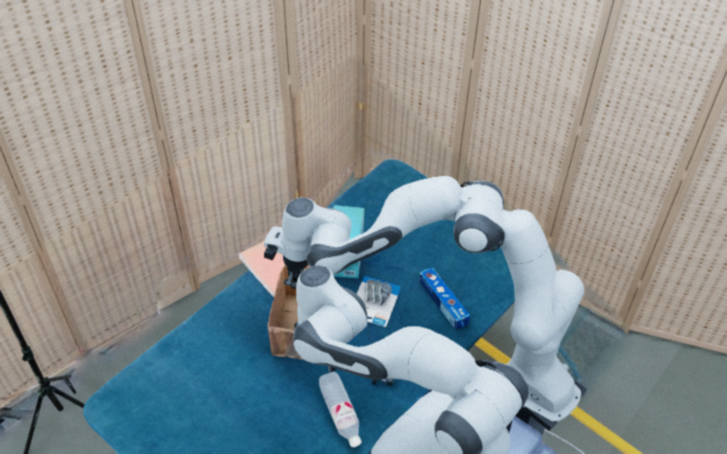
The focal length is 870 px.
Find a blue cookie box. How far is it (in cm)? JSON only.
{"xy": [442, 291], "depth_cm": 266.5}
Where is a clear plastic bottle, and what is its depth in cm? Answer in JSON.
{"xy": [337, 398], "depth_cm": 239.9}
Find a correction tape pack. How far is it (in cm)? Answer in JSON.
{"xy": [379, 308], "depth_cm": 267.1}
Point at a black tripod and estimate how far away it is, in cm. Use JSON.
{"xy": [28, 357], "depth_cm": 282.6}
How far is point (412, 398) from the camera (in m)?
2.470
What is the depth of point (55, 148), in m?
2.703
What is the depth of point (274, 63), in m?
3.053
